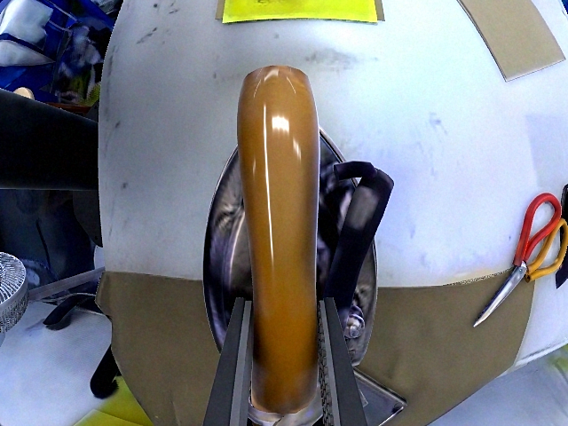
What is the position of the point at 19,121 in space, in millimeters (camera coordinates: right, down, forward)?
(-377, -131, 239)

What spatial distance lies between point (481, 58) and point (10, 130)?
623 mm

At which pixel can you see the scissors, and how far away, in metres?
(524, 249), 0.228 metres

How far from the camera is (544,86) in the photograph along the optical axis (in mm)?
225

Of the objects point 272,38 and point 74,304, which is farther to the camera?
point 74,304

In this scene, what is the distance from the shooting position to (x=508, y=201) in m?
0.240

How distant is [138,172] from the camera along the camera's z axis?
0.871 ft

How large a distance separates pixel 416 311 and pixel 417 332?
0.089 ft

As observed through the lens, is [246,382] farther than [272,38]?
No

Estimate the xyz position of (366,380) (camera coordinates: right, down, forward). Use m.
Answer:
(0.091, 0.186, 0.254)

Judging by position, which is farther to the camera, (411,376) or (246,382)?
(411,376)

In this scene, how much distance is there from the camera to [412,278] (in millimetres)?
252

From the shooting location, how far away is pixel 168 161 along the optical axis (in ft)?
0.861

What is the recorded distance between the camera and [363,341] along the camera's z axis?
0.603 ft

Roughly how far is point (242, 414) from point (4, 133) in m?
0.428

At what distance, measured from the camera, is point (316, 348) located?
0.109 m

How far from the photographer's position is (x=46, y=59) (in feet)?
1.892

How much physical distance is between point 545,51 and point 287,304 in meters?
0.494
